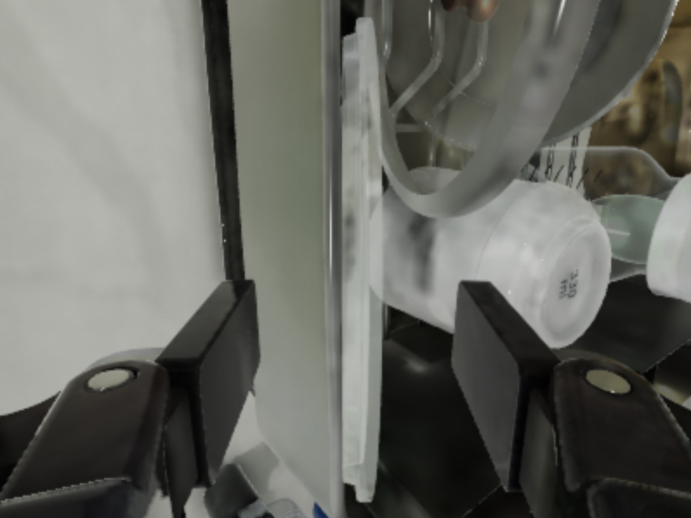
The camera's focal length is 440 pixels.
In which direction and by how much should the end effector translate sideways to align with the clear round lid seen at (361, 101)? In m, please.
right: 0.002 m
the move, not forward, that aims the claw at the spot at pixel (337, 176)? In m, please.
left: 0.004 m and up: 0.028 m
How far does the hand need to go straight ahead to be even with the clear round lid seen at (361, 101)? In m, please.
0.006 m
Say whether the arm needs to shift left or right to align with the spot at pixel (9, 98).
left
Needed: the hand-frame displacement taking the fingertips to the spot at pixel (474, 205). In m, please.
right: 0.037 m, up: 0.019 m and forward: 0.039 m
